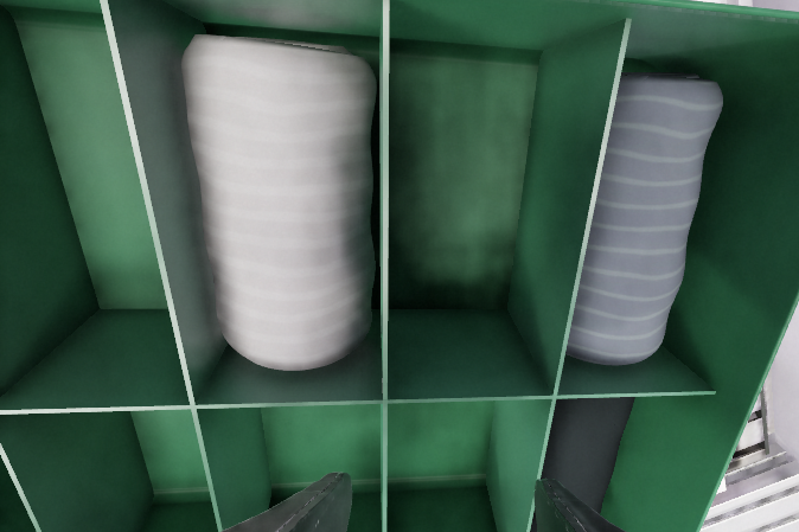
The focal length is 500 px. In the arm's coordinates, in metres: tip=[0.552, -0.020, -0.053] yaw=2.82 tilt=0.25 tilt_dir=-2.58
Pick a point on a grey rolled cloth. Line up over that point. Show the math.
Grey rolled cloth: at (295, 133)
Going straight down, the gripper lands at: (429, 399)
Gap right in the image ≈ -0.035 m
Gap up in the image ≈ 0.083 m
Image right, in the arm's axes = (cos(yaw), sin(yaw)) = (cos(2.82), sin(2.82)) = (-0.949, 0.316)
Image up, in the arm's axes = (-sin(yaw), cos(yaw)) = (-0.316, -0.949)
Move = gap right × image right + gap up × image up = -0.035 × (-0.949, 0.316) + 0.083 × (-0.316, -0.949) = (0.007, -0.090) m
Target = tip + move = (0.552, -0.020) + (0.007, -0.090) = (0.559, -0.110) m
Length of the move = √(0.007² + (-0.090)²) = 0.090 m
Already lined up (within 0.02 m)? 0.090 ≥ 0.02, so no
